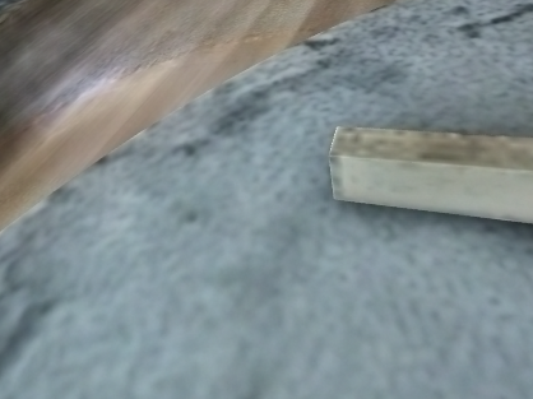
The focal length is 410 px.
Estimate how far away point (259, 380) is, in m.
0.12
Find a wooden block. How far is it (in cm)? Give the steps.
Position in the image: (380, 163)
Opposite edges: (463, 215), (468, 134)
Apparent span = sqrt((468 - 463)^2 + (215 - 134)^2) = 81 px
Actual span ≈ 2.8 cm
Depth = focal length * actual span / apparent span = 410 * 2.8 / 81 = 14.2 cm
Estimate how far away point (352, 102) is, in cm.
19.0
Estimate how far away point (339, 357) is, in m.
0.12
